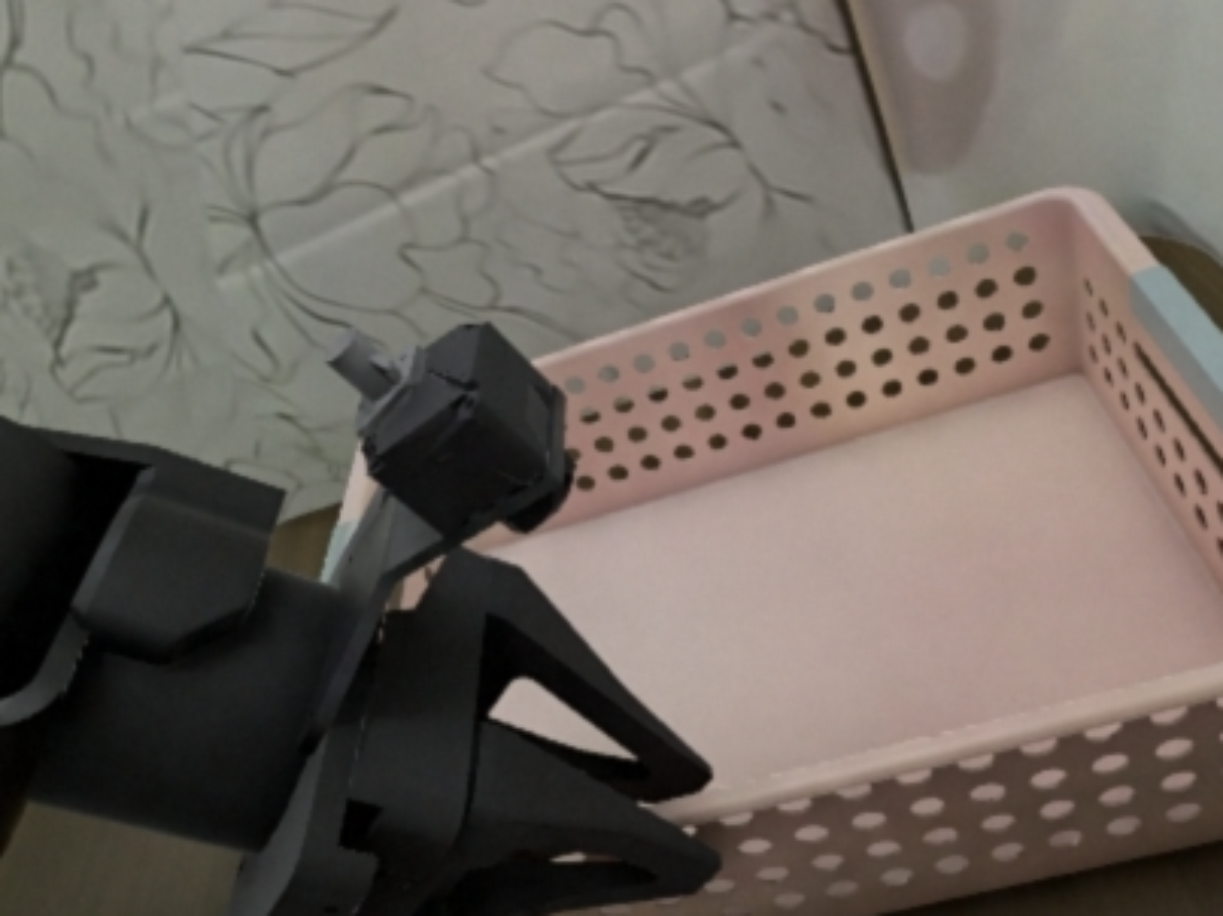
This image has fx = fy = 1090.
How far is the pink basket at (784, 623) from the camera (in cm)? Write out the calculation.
True span: about 21.8 cm
Edge pixels: (796, 273), (934, 903)
Span in pixels = sqrt((934 - 796)^2 + (903 - 273)^2) = 645 px
Depth = focal length * true span / span in pixels = 1090 * 21.8 / 645 = 36.8 cm
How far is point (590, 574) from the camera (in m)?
0.446
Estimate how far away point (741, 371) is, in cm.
43.0
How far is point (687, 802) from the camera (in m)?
0.255
